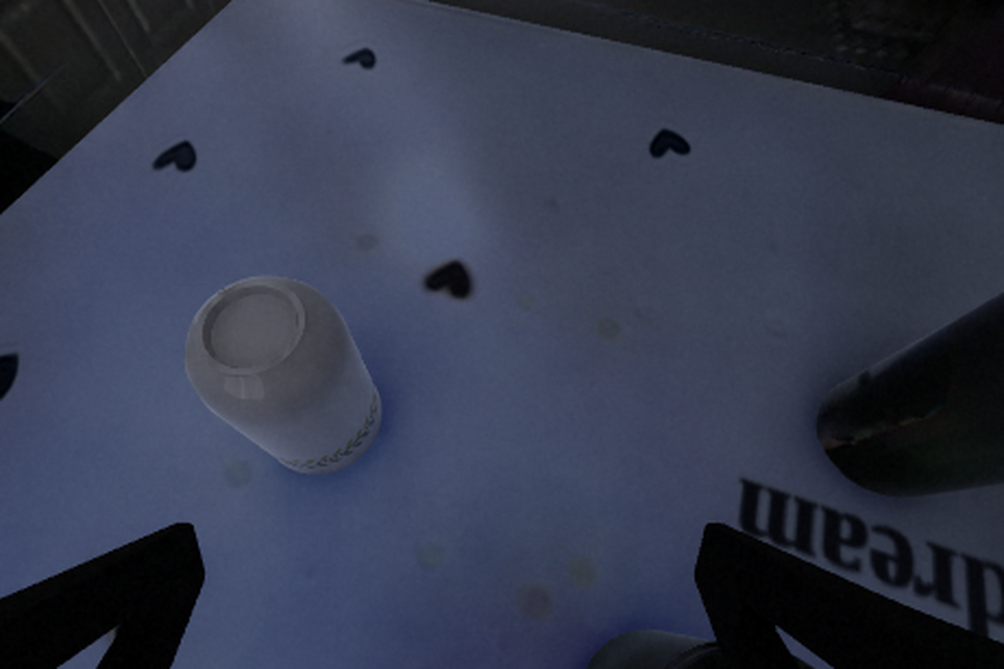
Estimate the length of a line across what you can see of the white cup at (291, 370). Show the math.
Physical span ~ 5.6 cm
Endpoints: (235, 427), (343, 319)
Span in the image = sqrt((343 - 235)**2 + (427 - 319)**2) = 153 px
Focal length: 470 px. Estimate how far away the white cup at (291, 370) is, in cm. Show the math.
Depth = focal length * physical span / span in the image = 470 * 5.6 / 153 = 17.2 cm
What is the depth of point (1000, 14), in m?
0.91
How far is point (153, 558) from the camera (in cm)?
8.0
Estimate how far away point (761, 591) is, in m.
0.07
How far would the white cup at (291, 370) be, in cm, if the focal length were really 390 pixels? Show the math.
Depth = focal length * physical span / span in the image = 390 * 5.6 / 153 = 14.3 cm
